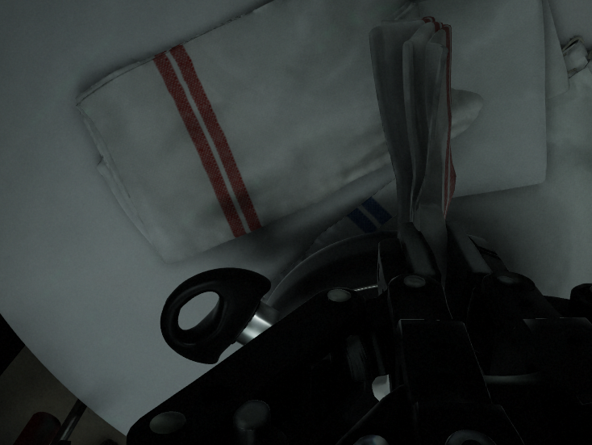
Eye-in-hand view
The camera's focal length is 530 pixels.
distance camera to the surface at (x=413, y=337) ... 94 millimetres
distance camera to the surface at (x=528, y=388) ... 90 millimetres
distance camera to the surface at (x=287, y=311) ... 364 millimetres
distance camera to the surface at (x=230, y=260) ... 456 millimetres
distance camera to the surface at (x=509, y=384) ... 91 millimetres
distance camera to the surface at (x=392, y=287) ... 120 millimetres
